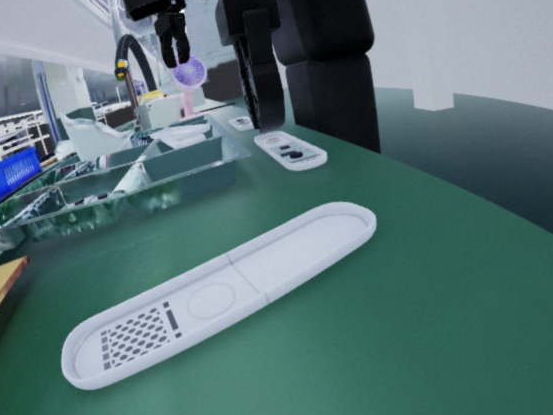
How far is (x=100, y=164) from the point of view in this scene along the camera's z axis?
37.7cm

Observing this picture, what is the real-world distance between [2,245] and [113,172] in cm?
14.3

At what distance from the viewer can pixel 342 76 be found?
48.1 cm

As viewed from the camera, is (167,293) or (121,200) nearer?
(167,293)

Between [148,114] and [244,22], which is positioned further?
[148,114]

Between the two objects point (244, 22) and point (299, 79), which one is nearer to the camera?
point (244, 22)

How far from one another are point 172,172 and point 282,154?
0.398 feet

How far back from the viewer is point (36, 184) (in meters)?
0.315

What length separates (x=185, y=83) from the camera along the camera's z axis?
77.2 centimetres

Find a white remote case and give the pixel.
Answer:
(284, 139)

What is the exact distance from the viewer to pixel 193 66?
793 mm

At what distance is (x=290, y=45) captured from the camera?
0.493 meters

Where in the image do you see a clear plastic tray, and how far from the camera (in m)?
(150, 163), 0.284 m

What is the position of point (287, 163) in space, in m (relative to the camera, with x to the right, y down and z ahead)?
(0.009, -0.035, 0.225)

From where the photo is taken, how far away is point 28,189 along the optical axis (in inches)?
11.52

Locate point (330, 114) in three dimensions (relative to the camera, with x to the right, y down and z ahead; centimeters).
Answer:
(10.0, -17.2, 50.5)

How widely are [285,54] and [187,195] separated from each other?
0.459 metres

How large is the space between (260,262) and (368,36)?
0.489 meters

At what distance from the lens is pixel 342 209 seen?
0.485 feet
